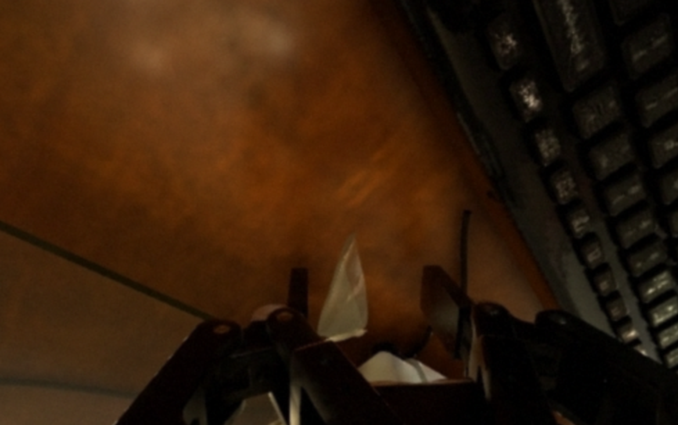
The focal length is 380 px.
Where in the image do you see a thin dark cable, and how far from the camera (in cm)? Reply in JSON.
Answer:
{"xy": [463, 243], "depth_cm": 17.3}

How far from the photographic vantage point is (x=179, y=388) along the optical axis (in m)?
0.088

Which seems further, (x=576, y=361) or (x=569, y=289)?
(x=569, y=289)

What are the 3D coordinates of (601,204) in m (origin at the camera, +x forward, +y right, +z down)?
(0.146, 0.097, -0.003)

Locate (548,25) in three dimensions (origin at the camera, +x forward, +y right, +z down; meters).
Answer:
(0.106, 0.058, -0.052)

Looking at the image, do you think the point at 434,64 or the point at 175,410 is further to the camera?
the point at 434,64

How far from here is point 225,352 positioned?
10.4 cm

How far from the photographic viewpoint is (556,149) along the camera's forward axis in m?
0.127

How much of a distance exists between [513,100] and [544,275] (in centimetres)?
8.3

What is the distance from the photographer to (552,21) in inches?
4.17

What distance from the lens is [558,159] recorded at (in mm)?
133

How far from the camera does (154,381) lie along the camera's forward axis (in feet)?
0.293

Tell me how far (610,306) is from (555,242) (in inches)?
1.85

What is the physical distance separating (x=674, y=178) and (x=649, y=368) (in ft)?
0.259

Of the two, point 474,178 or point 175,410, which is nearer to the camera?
point 175,410

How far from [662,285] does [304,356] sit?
0.164m

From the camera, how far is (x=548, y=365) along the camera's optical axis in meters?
0.123

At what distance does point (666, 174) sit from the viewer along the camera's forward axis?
140 millimetres
